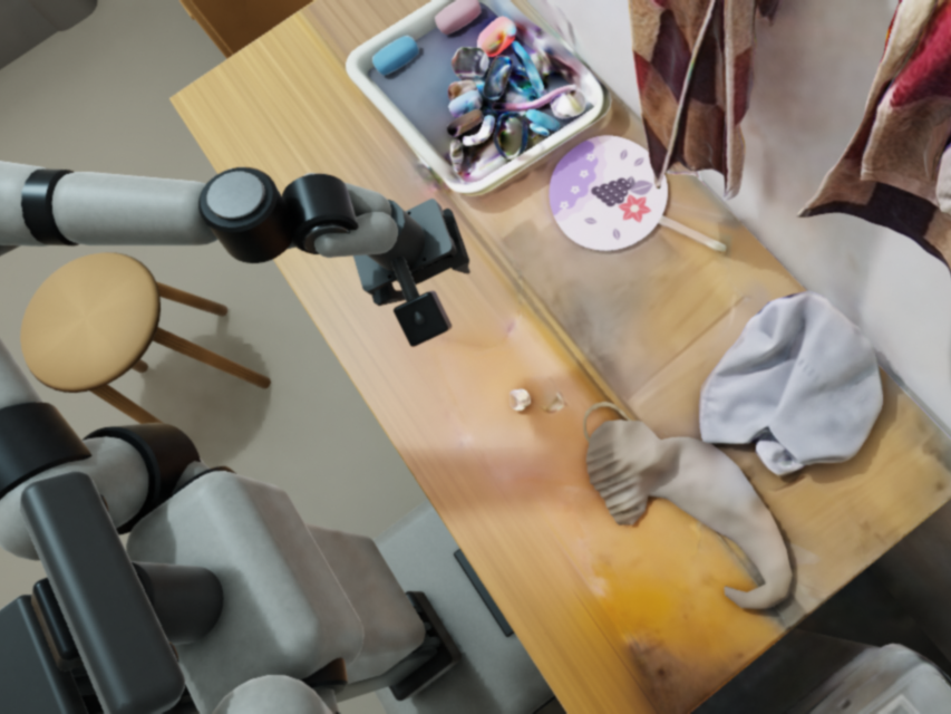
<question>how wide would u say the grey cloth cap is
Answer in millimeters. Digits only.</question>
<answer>189</answer>
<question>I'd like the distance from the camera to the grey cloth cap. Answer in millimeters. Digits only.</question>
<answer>855</answer>
